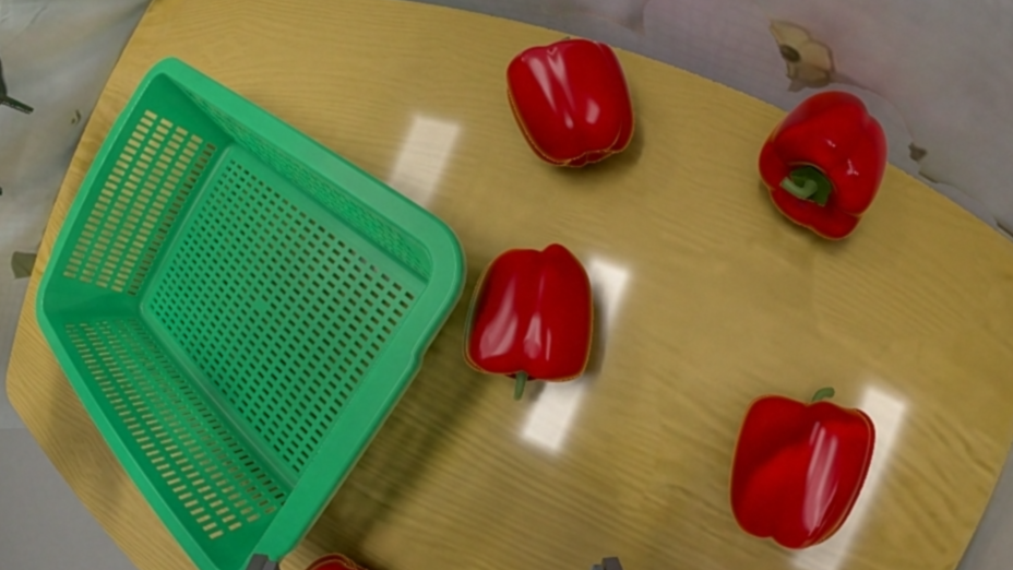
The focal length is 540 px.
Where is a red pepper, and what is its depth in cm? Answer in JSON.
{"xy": [541, 336], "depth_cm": 27.2}
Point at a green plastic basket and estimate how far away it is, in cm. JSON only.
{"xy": [306, 164], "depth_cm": 28.6}
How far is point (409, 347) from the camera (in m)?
0.258
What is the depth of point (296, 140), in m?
0.289
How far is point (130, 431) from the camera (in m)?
0.342
